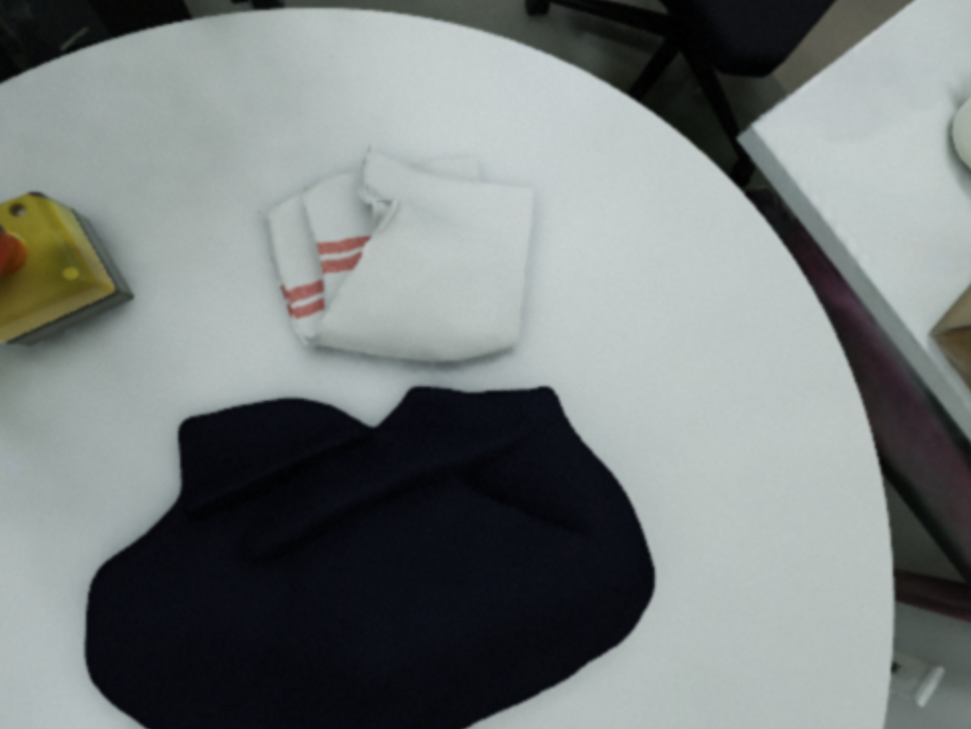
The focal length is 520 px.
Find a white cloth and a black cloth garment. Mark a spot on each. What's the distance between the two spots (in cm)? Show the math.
White cloth: pixel (465, 239), depth ≈ 40.1 cm
Black cloth garment: pixel (471, 561), depth ≈ 32.3 cm
Difference across the image ≈ 21.4 cm
Depth difference = 40.1 - 32.3 = 7.8 cm
Total distance = √(difference across the image² + depth difference²) = √(21.4² + 7.8²) = 22.8 cm
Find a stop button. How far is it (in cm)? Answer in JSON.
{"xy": [23, 257], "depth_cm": 31.8}
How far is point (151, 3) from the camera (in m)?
0.513
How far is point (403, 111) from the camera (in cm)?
45.4
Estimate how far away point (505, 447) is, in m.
0.365
